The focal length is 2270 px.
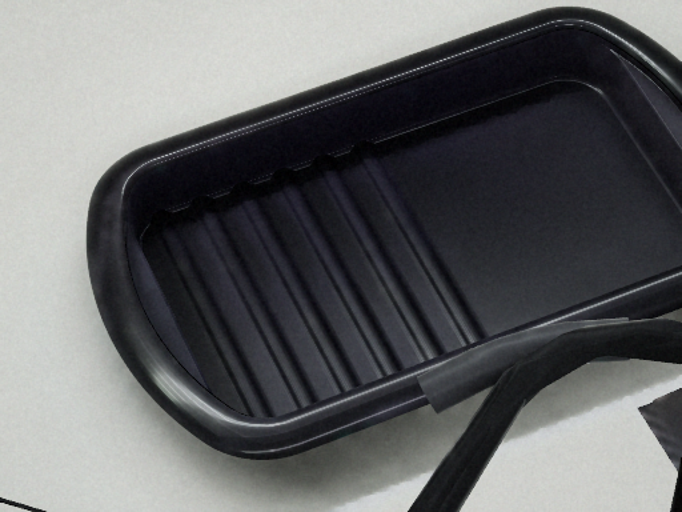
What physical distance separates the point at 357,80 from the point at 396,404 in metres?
0.152

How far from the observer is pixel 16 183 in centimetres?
91.4

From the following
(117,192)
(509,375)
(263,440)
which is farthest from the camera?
(117,192)

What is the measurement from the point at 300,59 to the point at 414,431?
19.0 cm

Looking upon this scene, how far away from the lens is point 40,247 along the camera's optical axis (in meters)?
0.895

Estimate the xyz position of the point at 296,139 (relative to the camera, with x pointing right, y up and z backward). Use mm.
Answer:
(-18, 46, -904)

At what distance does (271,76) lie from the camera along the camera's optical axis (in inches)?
37.32

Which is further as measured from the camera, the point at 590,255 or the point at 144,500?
the point at 590,255

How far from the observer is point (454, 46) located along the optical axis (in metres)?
0.915

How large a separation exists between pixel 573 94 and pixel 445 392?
1.978 ft

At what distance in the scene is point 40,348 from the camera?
86.6 cm

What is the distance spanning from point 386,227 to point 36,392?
153 millimetres

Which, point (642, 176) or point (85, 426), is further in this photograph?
point (642, 176)

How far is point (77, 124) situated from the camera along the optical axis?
0.933m

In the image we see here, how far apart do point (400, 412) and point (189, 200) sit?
144mm

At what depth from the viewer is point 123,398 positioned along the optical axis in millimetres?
852

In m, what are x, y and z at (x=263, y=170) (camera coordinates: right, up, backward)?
(-0.031, 0.034, -0.910)

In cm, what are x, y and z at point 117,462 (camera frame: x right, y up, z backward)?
(-8.2, -7.6, -83.5)

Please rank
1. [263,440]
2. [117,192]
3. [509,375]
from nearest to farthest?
[509,375] → [263,440] → [117,192]

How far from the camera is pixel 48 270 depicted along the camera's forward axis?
0.888 metres

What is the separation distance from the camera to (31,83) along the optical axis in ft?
3.105

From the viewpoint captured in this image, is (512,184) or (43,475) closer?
(43,475)

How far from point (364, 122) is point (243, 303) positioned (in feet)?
0.311
